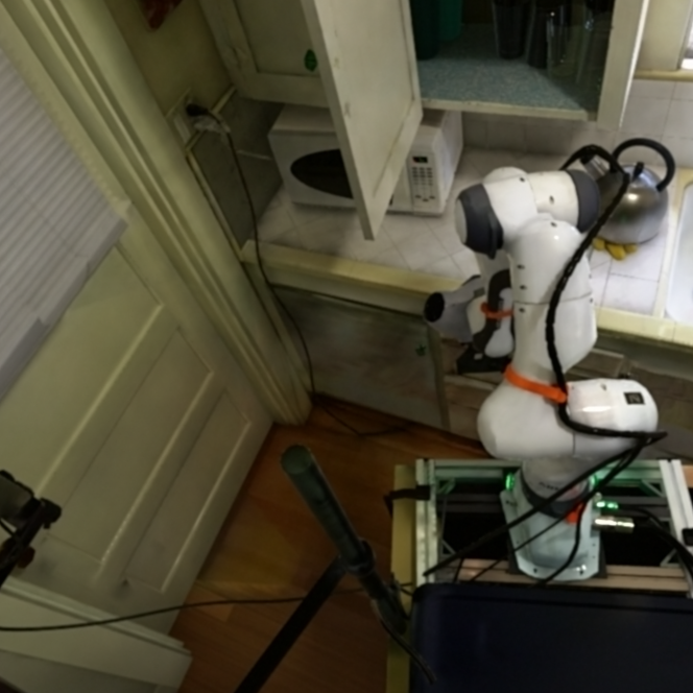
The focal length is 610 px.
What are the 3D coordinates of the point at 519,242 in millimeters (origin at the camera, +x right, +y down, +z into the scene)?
(243, -148, 850)

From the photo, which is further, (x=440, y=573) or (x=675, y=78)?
(x=675, y=78)

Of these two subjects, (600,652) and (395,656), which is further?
(395,656)

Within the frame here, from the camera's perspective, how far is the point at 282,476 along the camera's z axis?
2318 millimetres

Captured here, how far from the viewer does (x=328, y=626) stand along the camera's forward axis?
2.001 m

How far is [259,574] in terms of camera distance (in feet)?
6.999

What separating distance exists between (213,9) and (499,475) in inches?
47.94

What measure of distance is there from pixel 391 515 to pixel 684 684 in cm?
61.4

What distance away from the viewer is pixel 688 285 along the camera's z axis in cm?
159.5

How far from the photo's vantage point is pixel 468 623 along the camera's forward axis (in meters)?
0.986

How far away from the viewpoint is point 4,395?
127.1 cm

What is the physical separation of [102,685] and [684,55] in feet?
6.964

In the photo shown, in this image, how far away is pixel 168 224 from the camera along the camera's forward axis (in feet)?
4.933

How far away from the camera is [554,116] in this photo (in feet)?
4.185

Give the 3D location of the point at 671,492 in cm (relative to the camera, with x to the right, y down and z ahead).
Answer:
(61.5, 27.3, 116.8)

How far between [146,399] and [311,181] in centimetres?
76.4

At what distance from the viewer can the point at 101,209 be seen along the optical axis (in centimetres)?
135.8

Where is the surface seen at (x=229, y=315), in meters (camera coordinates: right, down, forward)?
(-0.354, -0.095, 1.813)

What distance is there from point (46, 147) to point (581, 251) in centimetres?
103.0

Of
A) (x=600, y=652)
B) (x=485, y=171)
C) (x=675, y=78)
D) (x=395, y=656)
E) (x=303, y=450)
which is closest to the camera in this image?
(x=303, y=450)

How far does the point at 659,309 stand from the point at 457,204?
28.03 inches

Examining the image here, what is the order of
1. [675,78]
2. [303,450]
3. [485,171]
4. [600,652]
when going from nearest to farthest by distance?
[303,450] → [600,652] → [675,78] → [485,171]

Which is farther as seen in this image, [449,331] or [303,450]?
[449,331]
